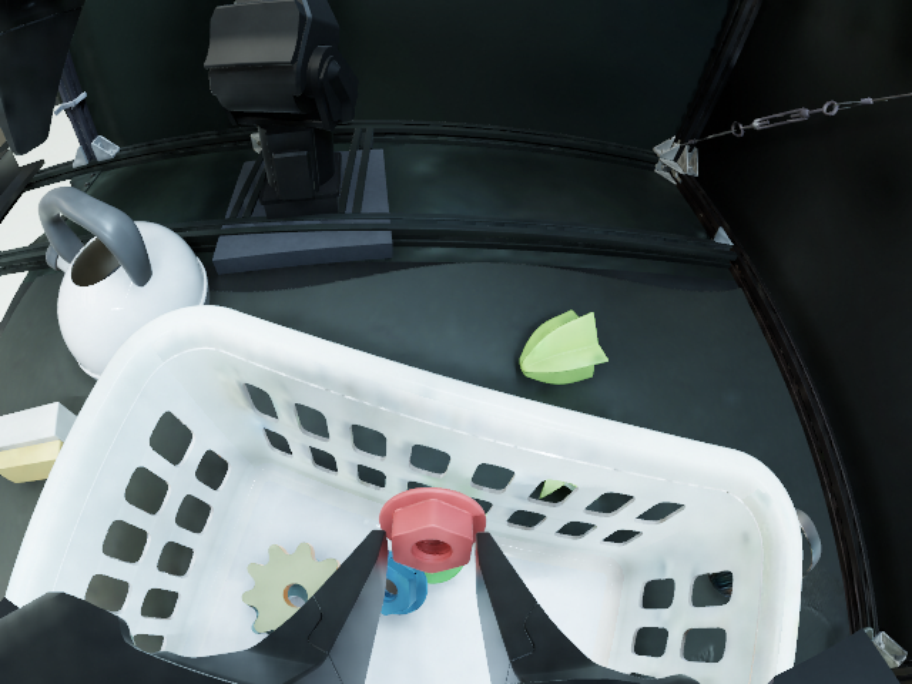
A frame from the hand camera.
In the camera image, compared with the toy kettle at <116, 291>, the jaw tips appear lower.
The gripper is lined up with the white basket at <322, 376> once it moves 34 millimeters to the left and 43 millimeters up.
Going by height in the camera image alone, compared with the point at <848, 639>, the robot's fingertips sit higher.
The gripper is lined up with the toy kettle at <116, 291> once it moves 196 millimeters to the left and 64 millimeters up.
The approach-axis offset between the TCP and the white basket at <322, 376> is 30 millimeters.
